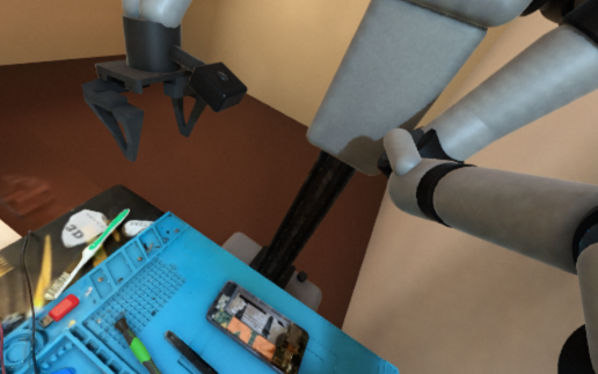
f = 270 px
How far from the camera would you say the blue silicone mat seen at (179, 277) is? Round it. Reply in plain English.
40 centimetres from the camera.
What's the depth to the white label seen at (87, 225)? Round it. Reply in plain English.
About 39 centimetres from the camera.
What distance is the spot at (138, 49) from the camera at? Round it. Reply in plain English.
It's roughly 23 centimetres from the lens.
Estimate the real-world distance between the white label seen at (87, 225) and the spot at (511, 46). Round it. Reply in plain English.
Just about 209 centimetres.
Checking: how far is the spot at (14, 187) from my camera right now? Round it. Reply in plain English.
105 centimetres.
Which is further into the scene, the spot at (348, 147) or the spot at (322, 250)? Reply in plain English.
The spot at (322, 250) is the farther one.
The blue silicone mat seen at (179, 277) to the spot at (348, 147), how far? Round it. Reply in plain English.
Roughly 39 centimetres in a straight line.
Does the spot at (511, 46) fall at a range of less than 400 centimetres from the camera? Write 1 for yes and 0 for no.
1
